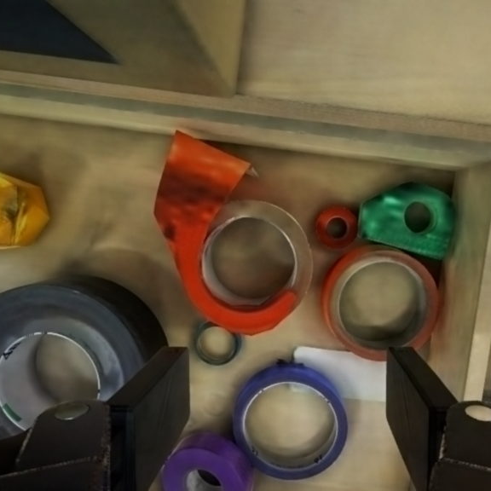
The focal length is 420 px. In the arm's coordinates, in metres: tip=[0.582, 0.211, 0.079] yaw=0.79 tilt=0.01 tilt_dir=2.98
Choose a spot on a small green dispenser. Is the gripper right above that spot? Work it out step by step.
Small green dispenser: at (386, 216)
Where the gripper would land: (302, 280)
Offset right in the image ≈ 0.064 m
Offset up in the image ≈ 0.046 m
Image right, in the arm's axes = (cos(yaw), sin(yaw)) = (cos(0.79), sin(0.79)) = (0.704, 0.710)
Image up, in the arm's axes = (-sin(yaw), cos(yaw)) = (-0.710, 0.704)
Move = offset right × image right + offset up × image up = 0.064 × (0.704, 0.710) + 0.046 × (-0.710, 0.704) = (0.012, 0.078) m
Goal = tip + move = (0.582, 0.211) + (0.012, 0.078) = (0.594, 0.289) m
Distance to move = √(0.012² + 0.078²) = 0.079 m
Lined up (within 0.02 m)? 0.079 ≥ 0.02, so no
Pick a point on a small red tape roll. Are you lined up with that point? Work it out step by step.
Small red tape roll: at (334, 243)
Where the gripper would land: (302, 280)
Offset right in the image ≈ 0.025 m
Offset up in the image ≈ 0.025 m
Image right, in the arm's axes = (cos(yaw), sin(yaw)) = (cos(0.79), sin(0.79)) = (0.704, 0.710)
Image up, in the arm's axes = (-sin(yaw), cos(yaw)) = (-0.710, 0.704)
Move = offset right × image right + offset up × image up = 0.025 × (0.704, 0.710) + 0.025 × (-0.710, 0.704) = (0.000, 0.035) m
Goal = tip + move = (0.582, 0.211) + (0.000, 0.035) = (0.582, 0.246) m
Distance to move = √(0.000² + 0.035²) = 0.035 m
Lined up (within 0.02 m)? 0.035 ≥ 0.02, so no
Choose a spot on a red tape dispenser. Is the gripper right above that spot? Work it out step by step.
Red tape dispenser: at (185, 232)
Where the gripper would land: (302, 280)
Offset right in the image ≈ -0.082 m
Offset up in the image ≈ 0.034 m
Image right, in the arm's axes = (cos(yaw), sin(yaw)) = (cos(0.79), sin(0.79)) = (0.704, 0.710)
Image up, in the arm's axes = (-sin(yaw), cos(yaw)) = (-0.710, 0.704)
Move = offset right × image right + offset up × image up = -0.082 × (0.704, 0.710) + 0.034 × (-0.710, 0.704) = (-0.082, -0.034) m
Goal = tip + move = (0.582, 0.211) + (-0.082, -0.034) = (0.500, 0.177) m
Distance to move = √((-0.082)² + (-0.034)²) = 0.089 m
Lined up (within 0.02 m)? 0.089 ≥ 0.02, so no
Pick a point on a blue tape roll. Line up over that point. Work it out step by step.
Blue tape roll: at (286, 470)
Where the gripper would land: (302, 280)
Offset right in the image ≈ -0.014 m
Offset up in the image ≈ -0.163 m
Image right, in the arm's axes = (cos(yaw), sin(yaw)) = (cos(0.79), sin(0.79)) = (0.704, 0.710)
Image up, in the arm's axes = (-sin(yaw), cos(yaw)) = (-0.710, 0.704)
Move = offset right × image right + offset up × image up = -0.014 × (0.704, 0.710) + (-0.163) × (-0.710, 0.704) = (0.106, -0.125) m
Goal = tip + move = (0.582, 0.211) + (0.106, -0.125) = (0.688, 0.086) m
Distance to move = √(0.106² + (-0.125)²) = 0.164 m
Lined up before the move (within 0.02 m)? 0.164 ≥ 0.02, so no
